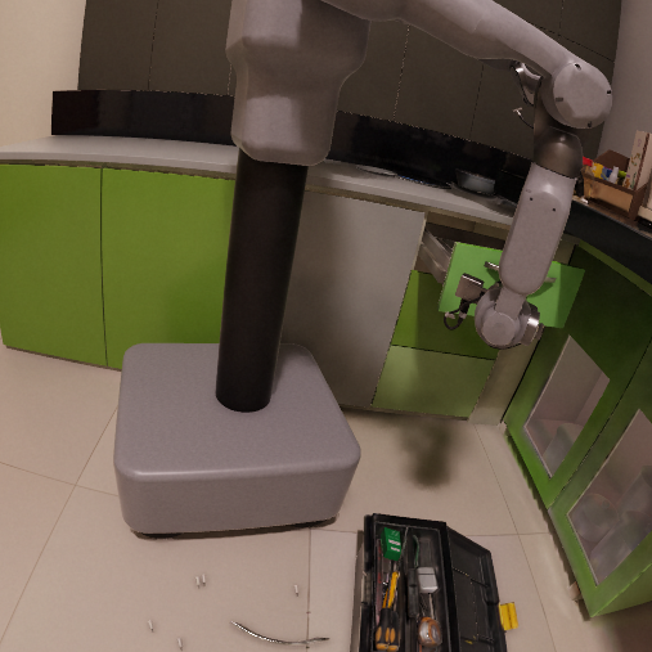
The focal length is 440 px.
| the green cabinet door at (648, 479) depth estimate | 77.1 centimeters. |
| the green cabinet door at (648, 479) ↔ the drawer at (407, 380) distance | 80.2 centimeters. |
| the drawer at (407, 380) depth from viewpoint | 138.9 centimeters. |
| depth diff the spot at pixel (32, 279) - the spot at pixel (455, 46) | 69.0 centimeters. |
